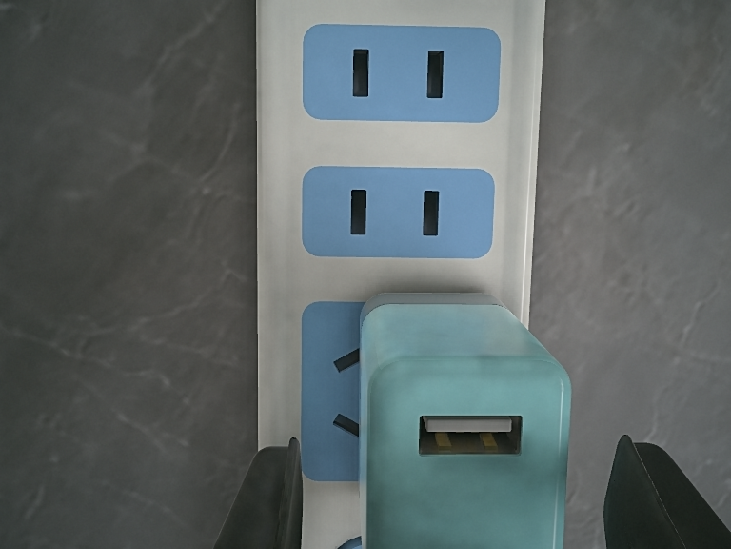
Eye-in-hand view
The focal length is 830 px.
> From the camera, how far is the spot at (255,167)?
About 6.8 inches
> What distance separates the spot at (138,213) from the camera?
About 6.9 inches
> pointing line of jaws within 1.3 inches of the spot at (386,354)
True or false?
True
> distance left right from fingers to the spot at (138,213)?
Left 2.4 inches
> Quick one: depth of the spot at (386,354)?
About 4.2 inches
> For the spot at (255,167), what's the left/right correction for the gripper?
Left 1.4 inches
